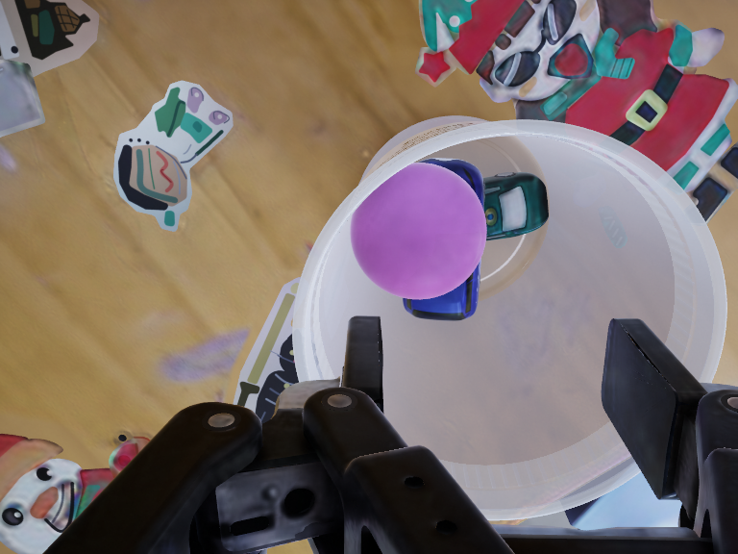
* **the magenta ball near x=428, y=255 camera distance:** 9.6 in
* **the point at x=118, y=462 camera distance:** 14.6 in
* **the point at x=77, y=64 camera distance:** 12.1 in
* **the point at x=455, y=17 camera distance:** 11.9 in
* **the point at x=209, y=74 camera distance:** 12.2 in
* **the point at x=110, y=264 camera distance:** 13.3 in
